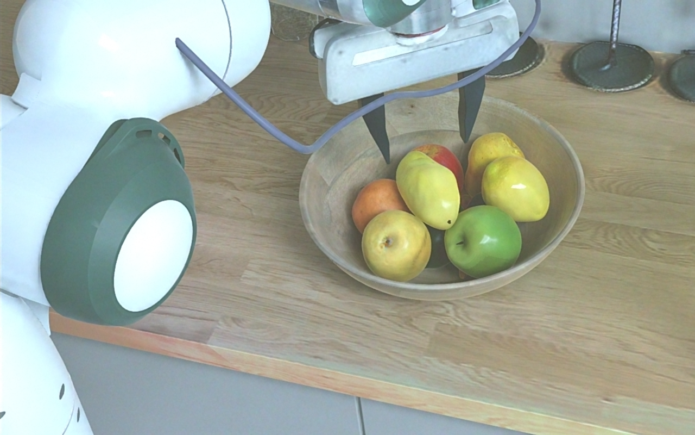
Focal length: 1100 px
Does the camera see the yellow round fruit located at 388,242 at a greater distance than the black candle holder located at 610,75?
no

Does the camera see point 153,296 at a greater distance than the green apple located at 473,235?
no

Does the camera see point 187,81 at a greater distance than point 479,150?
no

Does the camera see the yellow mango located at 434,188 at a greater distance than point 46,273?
yes

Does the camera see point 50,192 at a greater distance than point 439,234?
no

